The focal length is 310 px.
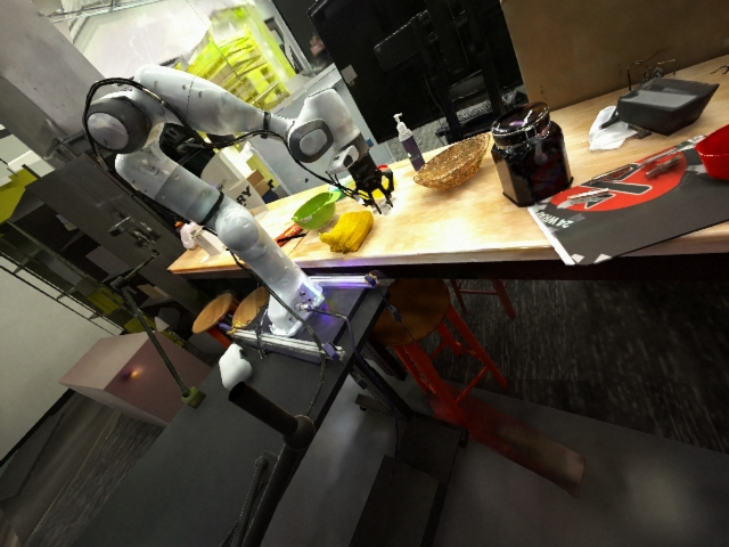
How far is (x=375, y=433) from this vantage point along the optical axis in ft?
5.16

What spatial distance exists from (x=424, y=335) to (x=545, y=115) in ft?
2.23

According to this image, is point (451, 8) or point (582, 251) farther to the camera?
point (451, 8)

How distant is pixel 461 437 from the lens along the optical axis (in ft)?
4.14

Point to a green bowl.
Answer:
(319,215)

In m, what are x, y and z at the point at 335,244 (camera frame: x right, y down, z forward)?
(-0.092, -0.092, 0.971)

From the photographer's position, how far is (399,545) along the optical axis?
103.2 cm

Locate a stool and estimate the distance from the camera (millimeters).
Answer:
(422, 321), 1048 millimeters

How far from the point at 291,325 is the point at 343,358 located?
0.787 feet

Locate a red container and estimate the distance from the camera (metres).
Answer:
[713, 152], 0.501 metres

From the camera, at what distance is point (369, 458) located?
4.914 feet

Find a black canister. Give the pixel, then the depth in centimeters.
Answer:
(531, 153), 60.8 centimeters

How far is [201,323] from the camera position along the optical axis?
203.3 centimetres

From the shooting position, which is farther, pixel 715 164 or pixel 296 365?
pixel 296 365

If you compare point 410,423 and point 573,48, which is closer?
point 573,48

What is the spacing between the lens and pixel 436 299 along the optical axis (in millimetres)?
1085

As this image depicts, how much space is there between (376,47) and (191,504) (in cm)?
218.0

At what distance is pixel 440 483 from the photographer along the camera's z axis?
3.630ft

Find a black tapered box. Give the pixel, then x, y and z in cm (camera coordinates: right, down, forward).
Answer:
[661,98], at (58.4, -34.4, 60.1)

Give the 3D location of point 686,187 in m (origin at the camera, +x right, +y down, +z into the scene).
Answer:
(0.530, -0.142, 0.503)

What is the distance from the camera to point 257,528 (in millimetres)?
279

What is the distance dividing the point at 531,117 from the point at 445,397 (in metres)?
1.01
